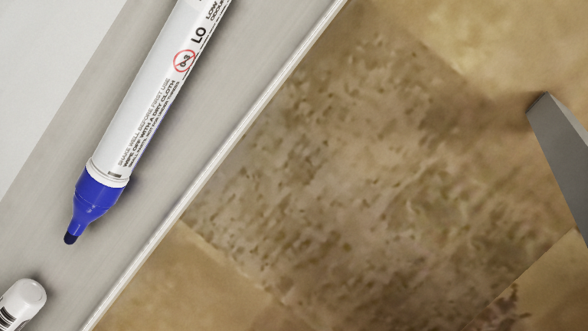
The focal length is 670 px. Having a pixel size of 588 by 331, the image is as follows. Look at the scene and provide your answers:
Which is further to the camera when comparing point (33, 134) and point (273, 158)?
point (273, 158)

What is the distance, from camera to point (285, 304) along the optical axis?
1186 millimetres

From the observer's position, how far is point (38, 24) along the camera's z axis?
18.0 centimetres

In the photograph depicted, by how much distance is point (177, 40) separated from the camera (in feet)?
0.691

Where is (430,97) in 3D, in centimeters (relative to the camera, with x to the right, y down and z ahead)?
(21.1, -10.4, 102.9)

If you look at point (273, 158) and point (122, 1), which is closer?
point (122, 1)

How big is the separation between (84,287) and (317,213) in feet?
2.859

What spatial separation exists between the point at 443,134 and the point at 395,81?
11.2cm

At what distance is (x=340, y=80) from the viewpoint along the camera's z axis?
105.4 cm

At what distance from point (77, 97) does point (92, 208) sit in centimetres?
4.0

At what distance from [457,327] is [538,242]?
200 millimetres

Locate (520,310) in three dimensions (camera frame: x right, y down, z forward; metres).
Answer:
(0.369, 0.237, 1.090)

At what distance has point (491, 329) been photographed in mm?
1111

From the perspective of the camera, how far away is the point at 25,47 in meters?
0.184

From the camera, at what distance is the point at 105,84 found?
0.775 feet

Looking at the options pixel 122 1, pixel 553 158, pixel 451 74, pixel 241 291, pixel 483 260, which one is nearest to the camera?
pixel 122 1

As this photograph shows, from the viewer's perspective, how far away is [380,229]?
1107mm
